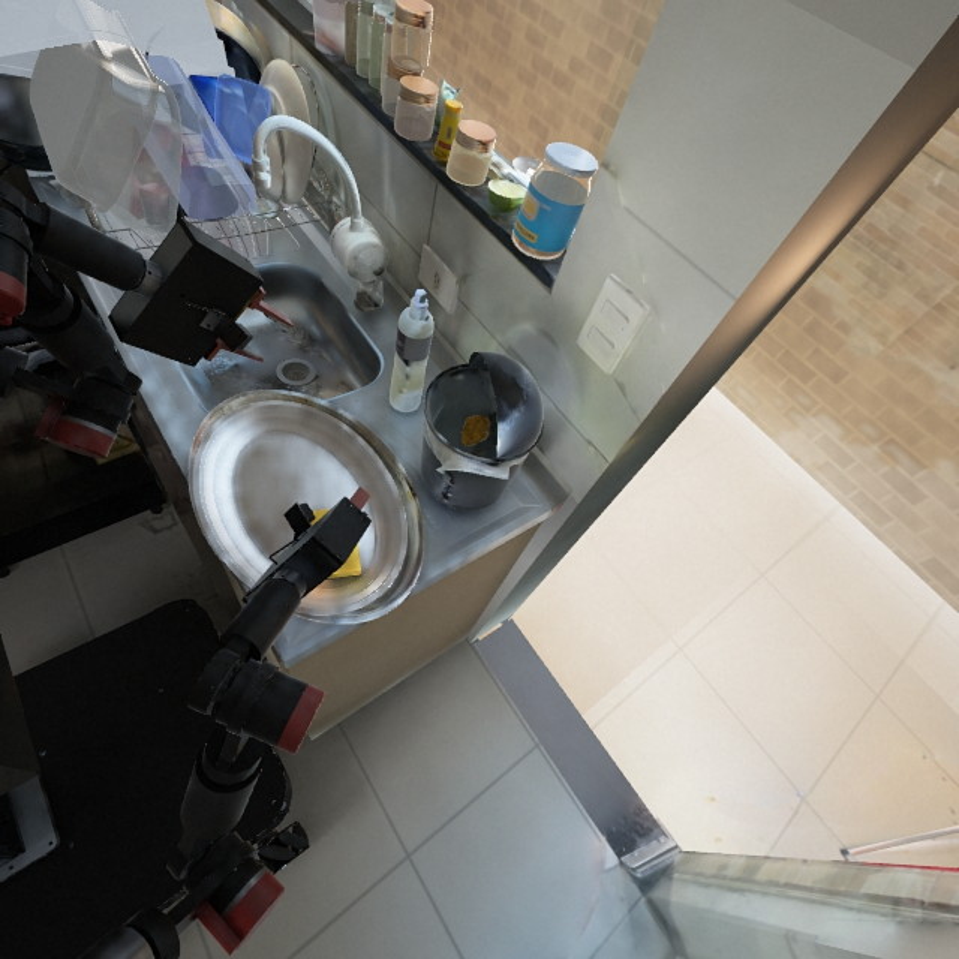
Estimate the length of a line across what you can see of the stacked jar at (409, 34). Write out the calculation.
True size ≈ 6.2 cm
Opposite edges: (392, 33), (431, 36)
Size in pixels = √((431 − 392)² + (36 − 33)²) = 39 px
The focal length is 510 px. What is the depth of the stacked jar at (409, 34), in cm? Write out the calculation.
Distance = focal length × true size / size in pixels = 510 × 6.2 / 39 = 81.1 cm
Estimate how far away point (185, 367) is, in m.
1.072
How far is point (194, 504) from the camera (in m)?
0.772
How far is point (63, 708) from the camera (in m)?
1.076
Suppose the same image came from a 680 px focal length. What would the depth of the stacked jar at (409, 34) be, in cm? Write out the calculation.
Distance = focal length × true size / size in pixels = 680 × 6.2 / 39 = 108.1 cm
